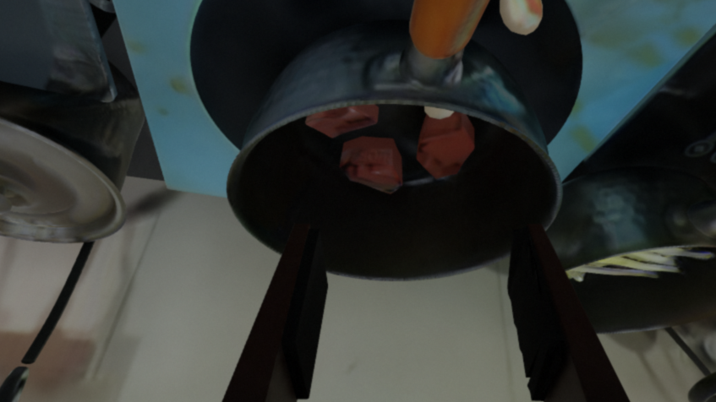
Operator: the reddish-pink chunk located at <374, 156>, width
(in mm) Reply in plain English.
Robot: The true width of the reddish-pink chunk located at <374, 156> is 48 millimeters.
Operator: Find the distance between the black cable located at <76, 268> and the reddish-pink chunk located at <374, 156>. (in mm) Reply in plain English.
Robot: A string stretched from the black cable located at <76, 268> to the reddish-pink chunk located at <374, 156> would measure 291 millimeters.
